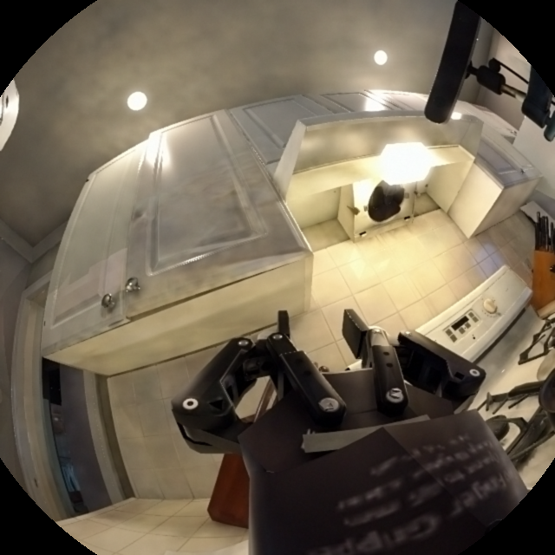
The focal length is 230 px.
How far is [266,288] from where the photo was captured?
462mm

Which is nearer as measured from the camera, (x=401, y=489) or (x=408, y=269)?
(x=401, y=489)

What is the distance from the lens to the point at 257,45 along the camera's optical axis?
0.698 metres

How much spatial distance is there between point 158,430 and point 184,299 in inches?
18.77

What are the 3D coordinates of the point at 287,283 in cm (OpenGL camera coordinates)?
(2.1, -1.2, -47.5)

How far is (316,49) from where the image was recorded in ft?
2.533

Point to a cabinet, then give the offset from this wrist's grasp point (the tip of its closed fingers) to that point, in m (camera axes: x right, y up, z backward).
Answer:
(493, 167), offset (0.807, 0.456, -0.353)

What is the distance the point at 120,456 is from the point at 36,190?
1504 mm

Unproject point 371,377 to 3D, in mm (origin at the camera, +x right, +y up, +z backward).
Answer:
(40, -43, -85)

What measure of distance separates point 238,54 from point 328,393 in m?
1.316

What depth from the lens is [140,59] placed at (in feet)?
1.834

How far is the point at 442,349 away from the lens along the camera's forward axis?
0.305 feet

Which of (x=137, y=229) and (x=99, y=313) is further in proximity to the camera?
(x=137, y=229)

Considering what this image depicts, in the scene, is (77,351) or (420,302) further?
(420,302)

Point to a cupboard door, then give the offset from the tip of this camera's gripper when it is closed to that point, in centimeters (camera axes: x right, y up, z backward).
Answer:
(208, 193), offset (-19.3, 23.1, -33.4)

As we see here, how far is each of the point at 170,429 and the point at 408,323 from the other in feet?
2.571

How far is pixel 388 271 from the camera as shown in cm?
69.8

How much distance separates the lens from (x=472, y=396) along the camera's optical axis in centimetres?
6.7

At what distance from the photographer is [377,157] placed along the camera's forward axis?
1.795 feet
